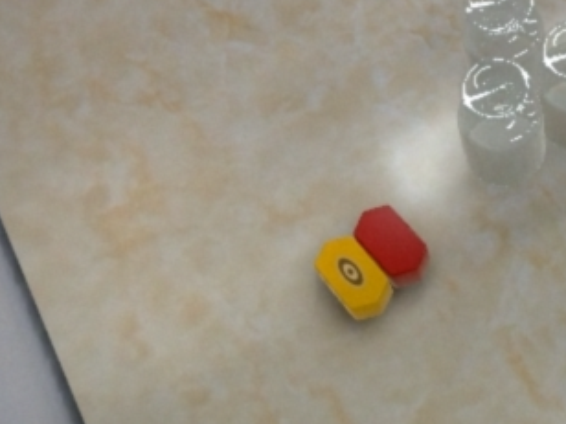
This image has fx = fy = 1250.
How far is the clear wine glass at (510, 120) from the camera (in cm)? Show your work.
Physical size ≈ 6.7 cm
Endpoints: (457, 124), (543, 118)
Size in the image = sqrt((543 - 457)^2 + (124 - 118)^2) = 86 px
Distance = focal length * physical size / size in the image = 1250 * 6.7 / 86 = 97.4 cm
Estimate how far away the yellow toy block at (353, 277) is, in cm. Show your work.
Physical size ≈ 7.1 cm
Endpoints: (325, 242), (382, 312)
Size in the image = sqrt((382 - 325)^2 + (312 - 242)^2) = 90 px
Distance = focal length * physical size / size in the image = 1250 * 7.1 / 90 = 98.6 cm
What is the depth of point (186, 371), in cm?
100.4
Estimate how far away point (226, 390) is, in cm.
99.5
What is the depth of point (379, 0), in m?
1.12
